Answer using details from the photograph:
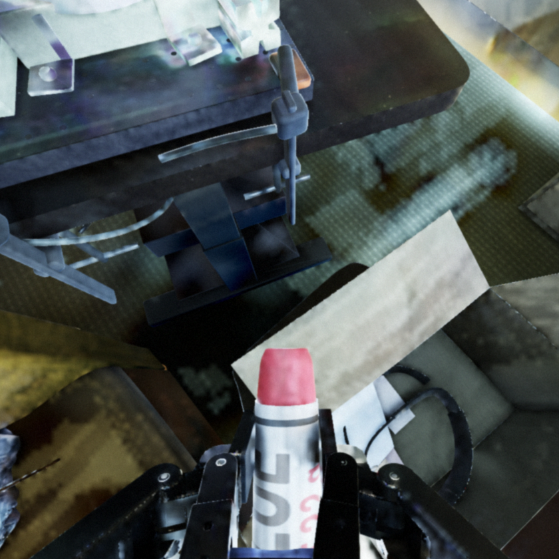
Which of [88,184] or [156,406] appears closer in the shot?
[88,184]

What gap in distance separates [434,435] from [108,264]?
3.601 feet

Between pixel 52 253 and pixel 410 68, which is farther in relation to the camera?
pixel 410 68

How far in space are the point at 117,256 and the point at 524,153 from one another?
1.69 m

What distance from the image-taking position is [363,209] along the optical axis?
108.8 centimetres

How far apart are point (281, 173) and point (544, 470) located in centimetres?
46.2

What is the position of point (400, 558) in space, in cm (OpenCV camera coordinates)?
(3.9, 8.8, 8.1)

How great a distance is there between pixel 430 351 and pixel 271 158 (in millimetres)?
397

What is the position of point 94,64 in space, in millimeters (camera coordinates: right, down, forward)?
(-156, -182, 265)

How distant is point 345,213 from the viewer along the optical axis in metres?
1.09

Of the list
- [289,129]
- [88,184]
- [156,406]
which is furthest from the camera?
[156,406]

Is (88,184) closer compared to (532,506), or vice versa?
(88,184)

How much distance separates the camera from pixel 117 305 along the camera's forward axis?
998 millimetres

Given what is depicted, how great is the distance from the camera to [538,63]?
1169mm

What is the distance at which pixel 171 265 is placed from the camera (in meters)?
0.92

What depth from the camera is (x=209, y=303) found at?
87.5cm

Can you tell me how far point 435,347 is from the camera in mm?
454

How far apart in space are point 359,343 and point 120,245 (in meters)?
1.03

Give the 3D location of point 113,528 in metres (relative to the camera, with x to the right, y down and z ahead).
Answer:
(-0.046, 0.071, 0.080)

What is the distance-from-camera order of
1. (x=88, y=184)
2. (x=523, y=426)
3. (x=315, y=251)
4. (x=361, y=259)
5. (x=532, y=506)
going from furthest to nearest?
(x=361, y=259) → (x=315, y=251) → (x=523, y=426) → (x=532, y=506) → (x=88, y=184)

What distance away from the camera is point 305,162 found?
1.18 metres

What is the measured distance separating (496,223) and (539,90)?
0.72 m

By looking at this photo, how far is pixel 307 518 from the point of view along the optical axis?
119 millimetres
